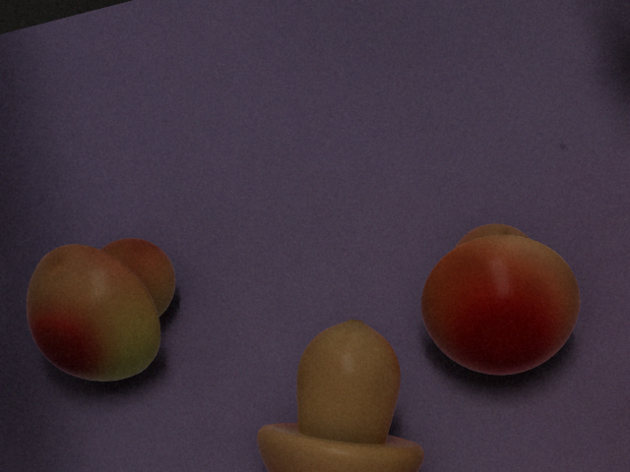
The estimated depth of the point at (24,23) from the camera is 189 centimeters.
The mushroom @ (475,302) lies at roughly 49 centimeters from the camera.
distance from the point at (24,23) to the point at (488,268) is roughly 155 centimeters
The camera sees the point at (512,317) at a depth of 48 centimeters.
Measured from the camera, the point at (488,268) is 49 centimeters away.
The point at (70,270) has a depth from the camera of 51 centimeters.
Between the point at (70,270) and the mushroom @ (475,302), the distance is 17 centimeters.
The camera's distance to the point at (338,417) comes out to 46 centimeters.
